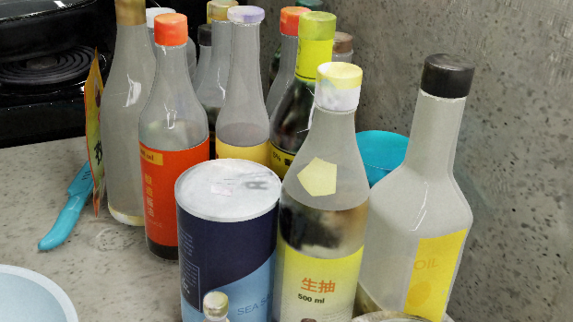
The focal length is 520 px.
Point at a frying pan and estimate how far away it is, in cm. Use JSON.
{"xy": [23, 32], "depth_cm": 77.8}
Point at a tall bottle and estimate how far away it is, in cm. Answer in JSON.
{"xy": [235, 117], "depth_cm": 45.9}
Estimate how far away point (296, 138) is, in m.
0.442
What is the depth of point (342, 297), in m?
0.403
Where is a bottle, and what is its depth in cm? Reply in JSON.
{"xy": [439, 217], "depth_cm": 34.8}
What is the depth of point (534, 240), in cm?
38.5
